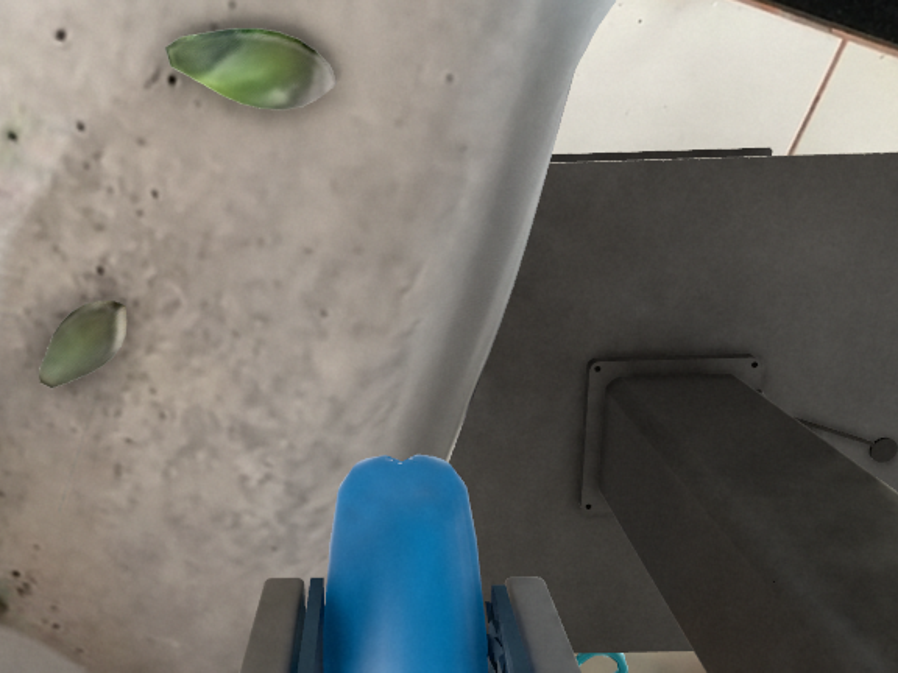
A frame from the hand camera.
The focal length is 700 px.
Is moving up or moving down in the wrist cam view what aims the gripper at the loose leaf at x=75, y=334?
Move up in the image.
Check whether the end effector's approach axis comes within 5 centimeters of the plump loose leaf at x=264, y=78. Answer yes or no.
no
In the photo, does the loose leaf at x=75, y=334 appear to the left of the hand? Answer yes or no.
yes
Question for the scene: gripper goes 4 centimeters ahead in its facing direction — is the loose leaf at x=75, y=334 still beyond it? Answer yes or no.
yes
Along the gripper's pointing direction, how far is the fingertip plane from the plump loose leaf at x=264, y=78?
Roughly 7.2 centimeters ahead of the tips.
